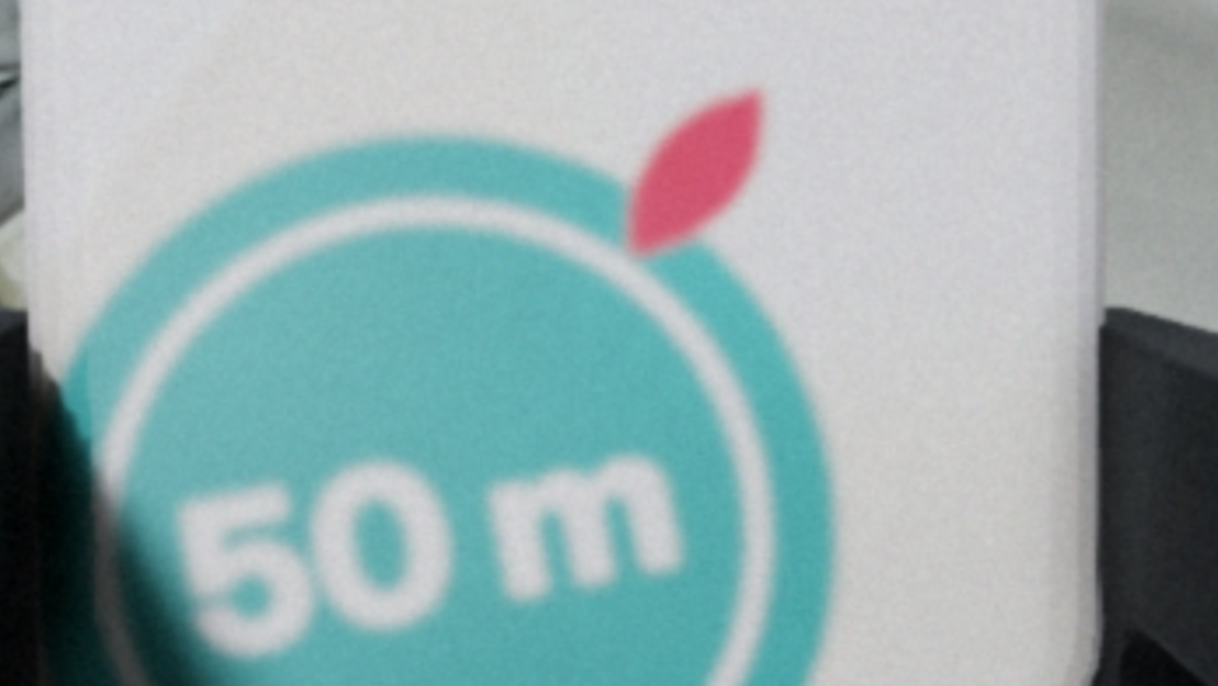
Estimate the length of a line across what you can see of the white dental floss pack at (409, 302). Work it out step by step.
Real size ≈ 3.9 cm
Opposite edges: (28, 313), (1105, 282)
Size in the image = √((1105 - 28)² + (313 - 282)²) = 1077 px
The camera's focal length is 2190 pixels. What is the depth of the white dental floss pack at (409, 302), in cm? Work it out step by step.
Depth = focal length · real size / size in the image = 2190 · 3.9 / 1077 = 7.9 cm
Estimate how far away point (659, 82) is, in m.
0.080
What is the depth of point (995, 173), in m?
0.080
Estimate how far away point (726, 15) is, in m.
0.080
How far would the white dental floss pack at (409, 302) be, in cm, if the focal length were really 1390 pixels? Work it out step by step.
Depth = focal length · real size / size in the image = 1390 · 3.9 / 1077 = 5.0 cm
